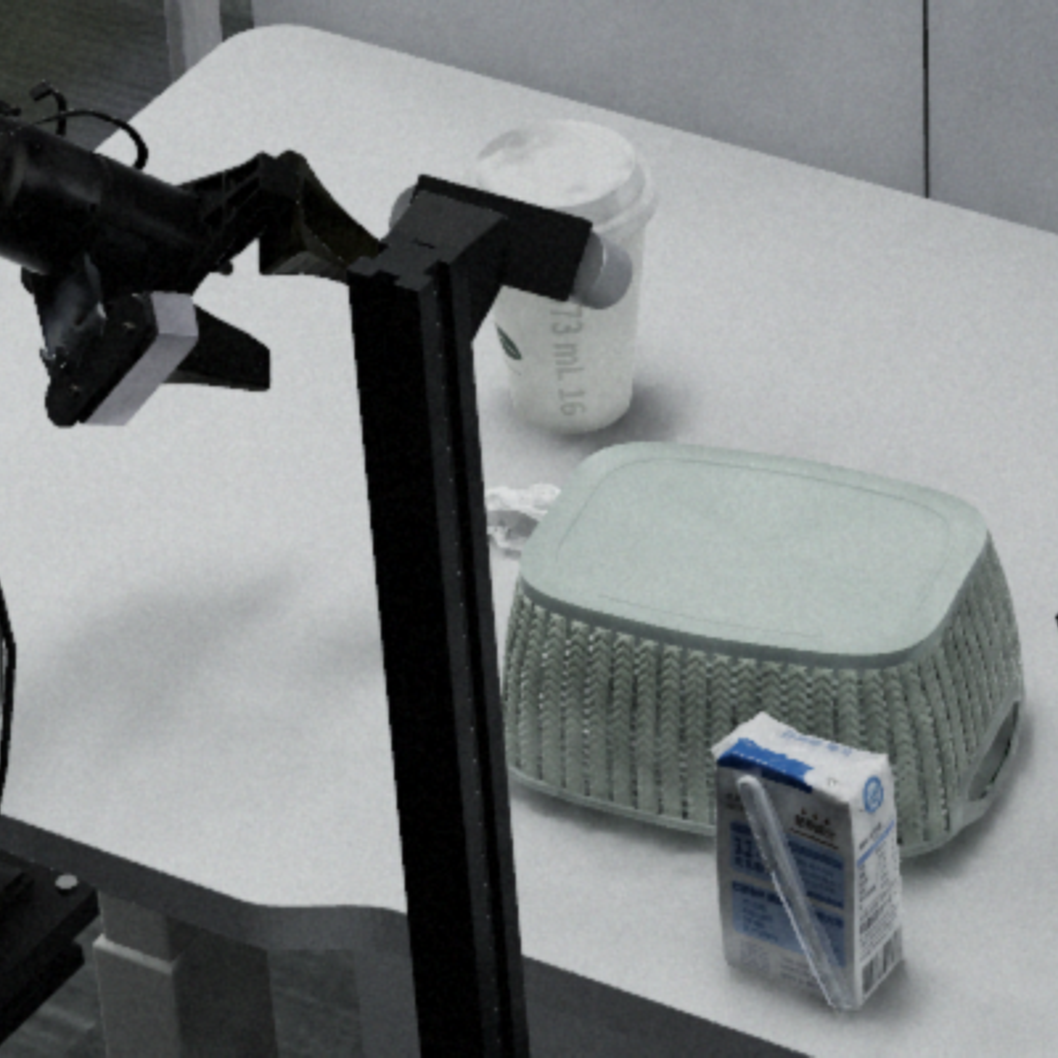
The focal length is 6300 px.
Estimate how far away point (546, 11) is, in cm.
311.1
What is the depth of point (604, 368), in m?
2.874
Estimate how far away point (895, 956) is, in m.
2.564
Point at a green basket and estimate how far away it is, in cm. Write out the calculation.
Location: (805, 599)
Edges: (510, 615), (1023, 680)
Apparent size = √((1023 − 510)² + (680 − 615)²) = 517 px
Physical size ≈ 22.0 cm
Depth = focal length × physical size / apparent size = 6300 × 22.0 / 517 = 268.1 cm
